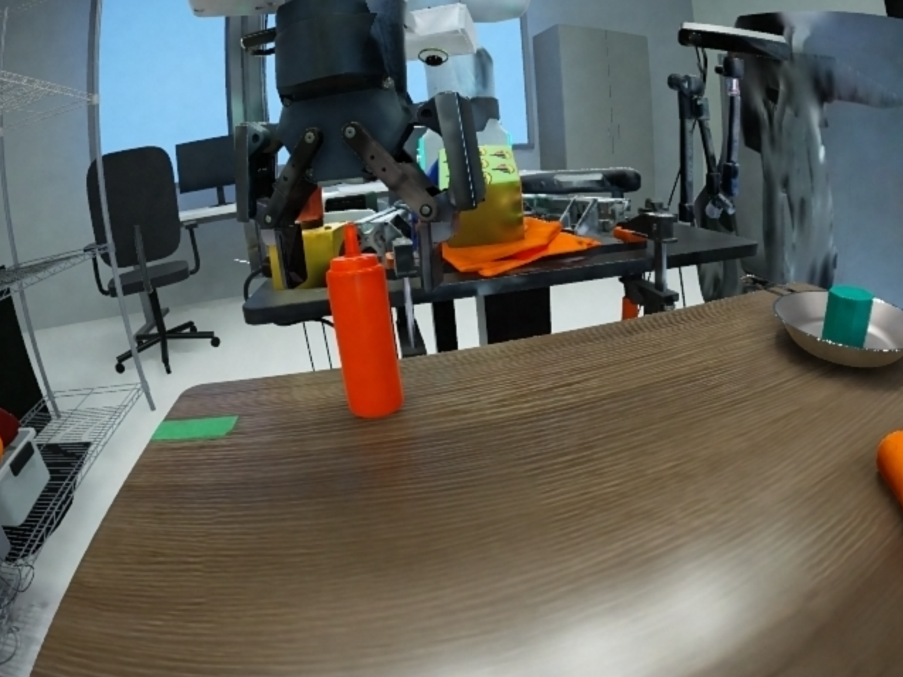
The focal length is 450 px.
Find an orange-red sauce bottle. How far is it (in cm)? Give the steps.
Pixel: (369, 367)
Edges: (348, 224), (376, 417)
Apparent span = sqrt((376 - 348)^2 + (417 - 224)^2) = 195 px
True span ≈ 11.3 cm
Distance from the camera = focal length * true span / apparent span = 450 * 11.3 / 195 = 26.1 cm
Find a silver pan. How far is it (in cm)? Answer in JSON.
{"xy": [804, 306], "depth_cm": 33.2}
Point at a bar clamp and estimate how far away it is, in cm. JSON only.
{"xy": [652, 228], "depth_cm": 44.7}
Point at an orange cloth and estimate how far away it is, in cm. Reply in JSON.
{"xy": [549, 237], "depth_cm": 46.9}
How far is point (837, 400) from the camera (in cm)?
21.5
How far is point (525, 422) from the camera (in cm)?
24.2
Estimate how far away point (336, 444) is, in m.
0.227
